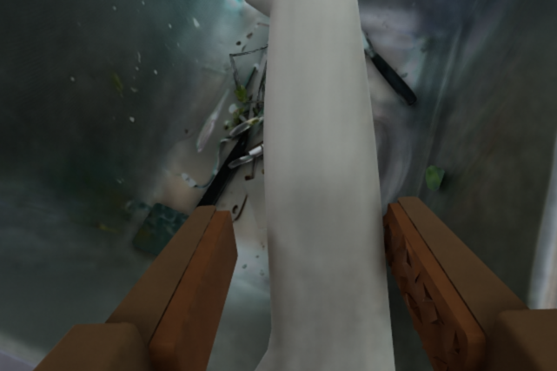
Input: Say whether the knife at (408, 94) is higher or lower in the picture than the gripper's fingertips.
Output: higher
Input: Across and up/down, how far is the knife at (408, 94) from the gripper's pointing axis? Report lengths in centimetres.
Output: right by 15.8 centimetres, then down by 2.5 centimetres
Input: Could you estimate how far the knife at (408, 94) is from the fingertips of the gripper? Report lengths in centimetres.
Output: 44.6 centimetres
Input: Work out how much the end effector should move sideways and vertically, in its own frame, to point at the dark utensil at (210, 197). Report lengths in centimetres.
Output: left by 12.7 centimetres, then down by 15.8 centimetres
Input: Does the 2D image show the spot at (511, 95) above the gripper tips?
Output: yes
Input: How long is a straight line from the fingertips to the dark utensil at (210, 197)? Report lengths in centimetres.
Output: 40.5 centimetres
